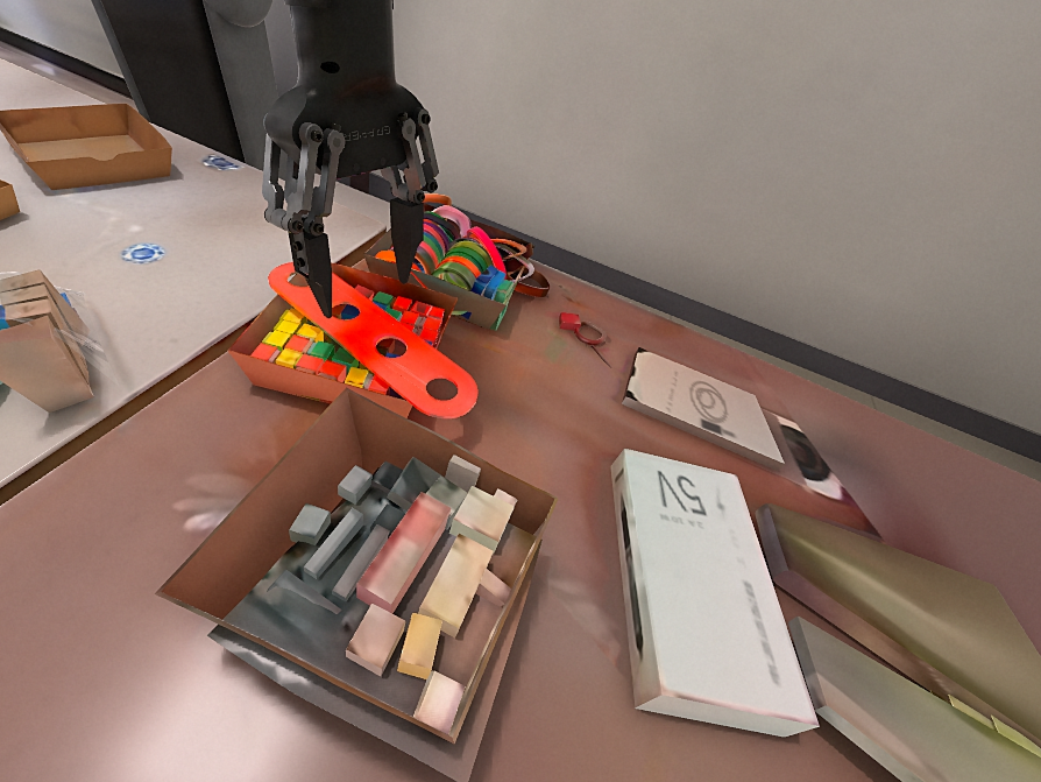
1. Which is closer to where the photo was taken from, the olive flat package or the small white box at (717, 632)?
small white box
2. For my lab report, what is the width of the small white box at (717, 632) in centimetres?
9.0
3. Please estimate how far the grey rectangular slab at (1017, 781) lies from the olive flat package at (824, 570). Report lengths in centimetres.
11.2
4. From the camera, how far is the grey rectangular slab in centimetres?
23.2
